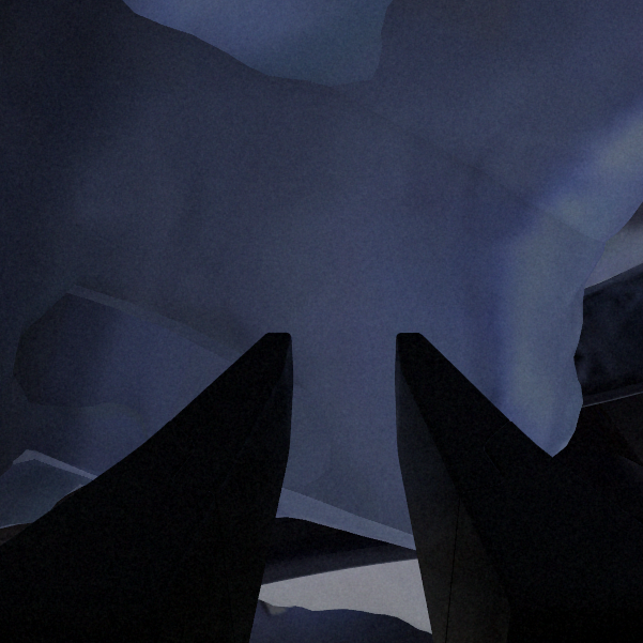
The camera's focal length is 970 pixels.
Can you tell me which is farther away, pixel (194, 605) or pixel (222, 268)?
Pixel (222, 268).
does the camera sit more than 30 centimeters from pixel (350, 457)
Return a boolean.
False
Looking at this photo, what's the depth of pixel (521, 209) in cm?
24.9 centimeters.
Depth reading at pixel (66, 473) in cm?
24.0 centimeters.
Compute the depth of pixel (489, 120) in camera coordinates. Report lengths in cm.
22.8 centimeters.
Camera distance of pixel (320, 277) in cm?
23.8 centimeters.
